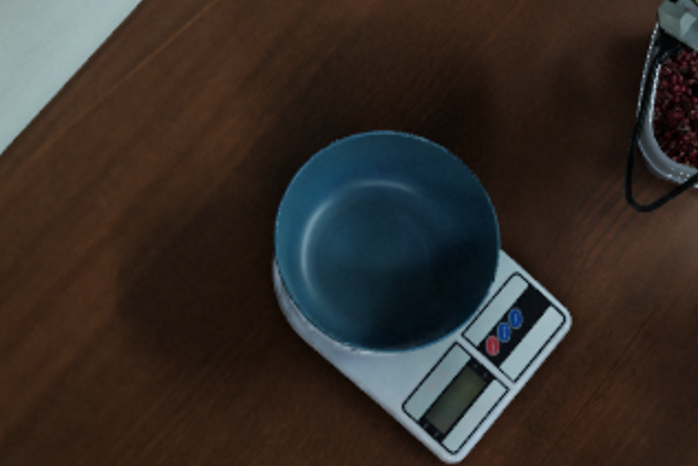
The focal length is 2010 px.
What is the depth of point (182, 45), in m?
1.601
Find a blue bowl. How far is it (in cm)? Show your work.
Position in the image: (425, 266)
Edge pixels: (274, 241), (499, 241)
Span in the image = 499 − 274 = 225 px
Real span ≈ 16.6 cm
Depth = focal length × real span ÷ span in the image = 2010 × 16.6 ÷ 225 = 148.3 cm
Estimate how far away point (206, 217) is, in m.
1.558
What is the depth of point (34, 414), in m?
1.486
